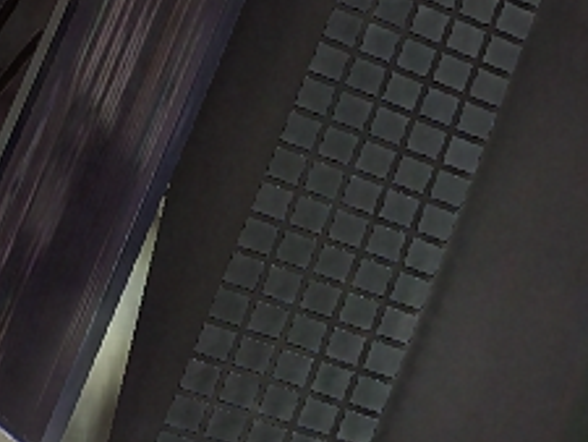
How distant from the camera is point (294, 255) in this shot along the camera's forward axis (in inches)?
84.72

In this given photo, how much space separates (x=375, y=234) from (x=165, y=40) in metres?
0.157

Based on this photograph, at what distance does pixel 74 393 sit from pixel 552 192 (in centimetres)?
25.2

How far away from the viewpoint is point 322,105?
2166 millimetres

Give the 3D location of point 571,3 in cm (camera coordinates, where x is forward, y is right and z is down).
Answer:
(218.6, 13.4, -10.5)

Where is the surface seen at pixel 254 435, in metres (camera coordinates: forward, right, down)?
(2.135, -0.019, 0.101)

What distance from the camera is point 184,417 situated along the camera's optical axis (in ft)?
7.003

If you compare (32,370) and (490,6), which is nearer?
(32,370)

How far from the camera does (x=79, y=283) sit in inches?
81.38

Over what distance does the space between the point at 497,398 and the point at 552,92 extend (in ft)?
0.498

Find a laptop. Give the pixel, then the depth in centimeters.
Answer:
(343, 241), 215.4 centimeters

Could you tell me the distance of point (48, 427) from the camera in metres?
2.097

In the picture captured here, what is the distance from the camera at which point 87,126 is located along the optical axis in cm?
200.5

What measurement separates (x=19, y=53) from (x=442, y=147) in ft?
0.683

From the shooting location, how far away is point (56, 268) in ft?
6.653

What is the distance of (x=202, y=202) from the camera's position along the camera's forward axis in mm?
2155
